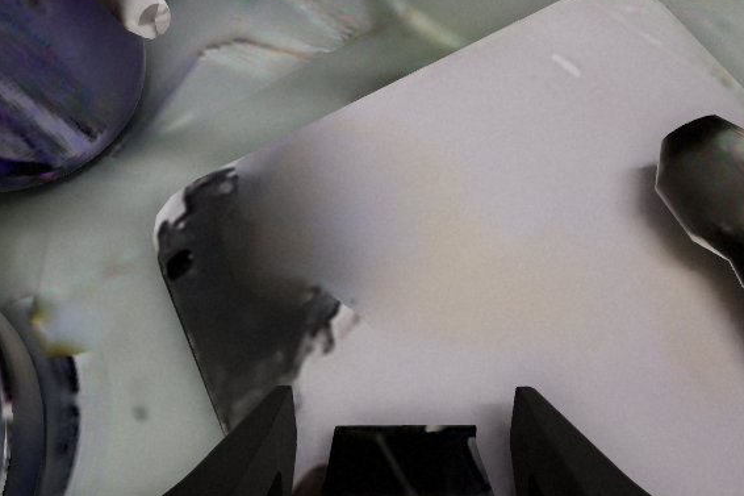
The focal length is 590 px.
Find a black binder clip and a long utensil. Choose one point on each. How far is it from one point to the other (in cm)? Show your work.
Black binder clip: at (387, 455), depth ≈ 10.4 cm
Long utensil: at (738, 199), depth ≈ 11.1 cm
Difference in the image plane ≈ 8.1 cm
Depth difference = 11.1 − 10.4 = 0.7 cm
Distance = √(difference in the image plane² + depth difference²) = √(8.1² + 0.7²) = 8.1 cm
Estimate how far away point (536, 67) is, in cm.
14.9
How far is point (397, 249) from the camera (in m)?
0.132
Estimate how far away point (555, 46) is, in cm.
15.1
